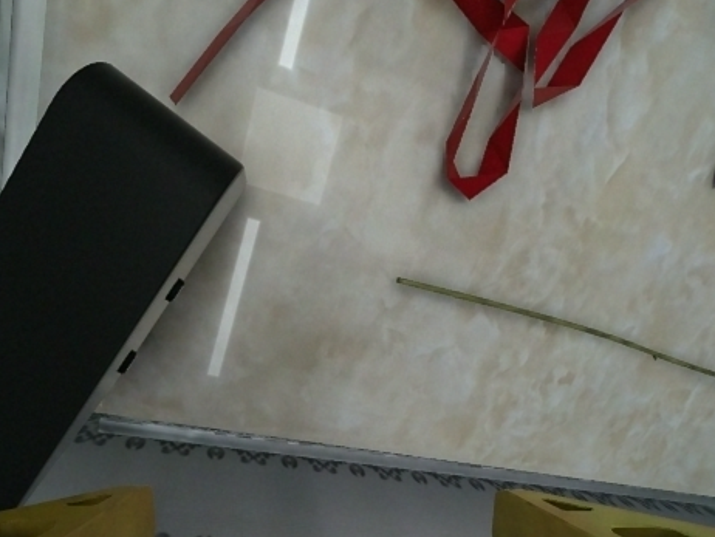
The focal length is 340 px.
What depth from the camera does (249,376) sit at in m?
0.20

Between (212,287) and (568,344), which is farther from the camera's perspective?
(568,344)

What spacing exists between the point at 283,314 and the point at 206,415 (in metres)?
0.08

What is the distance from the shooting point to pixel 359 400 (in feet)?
0.76

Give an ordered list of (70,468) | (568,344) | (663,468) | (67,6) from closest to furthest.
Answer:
(67,6) < (70,468) < (568,344) < (663,468)

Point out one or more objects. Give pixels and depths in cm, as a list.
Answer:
- black box [51,316]: 7.5 cm
- red ribbon [491,19]: 20.3 cm

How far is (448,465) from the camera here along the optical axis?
0.887 feet

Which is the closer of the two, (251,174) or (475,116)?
(251,174)

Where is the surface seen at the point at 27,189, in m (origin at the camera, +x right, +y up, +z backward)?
(-0.077, 0.018, -0.069)

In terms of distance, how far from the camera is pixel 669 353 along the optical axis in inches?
11.95

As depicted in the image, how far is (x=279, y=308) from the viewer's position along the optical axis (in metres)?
0.20

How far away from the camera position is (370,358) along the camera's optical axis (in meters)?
0.23

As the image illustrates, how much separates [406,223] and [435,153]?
4.2cm

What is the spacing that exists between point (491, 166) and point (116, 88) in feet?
0.63

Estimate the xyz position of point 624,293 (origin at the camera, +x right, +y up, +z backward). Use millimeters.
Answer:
(182, -21, -278)

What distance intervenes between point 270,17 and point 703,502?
53.8 cm

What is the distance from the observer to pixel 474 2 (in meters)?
0.20

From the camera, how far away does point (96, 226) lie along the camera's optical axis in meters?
0.07
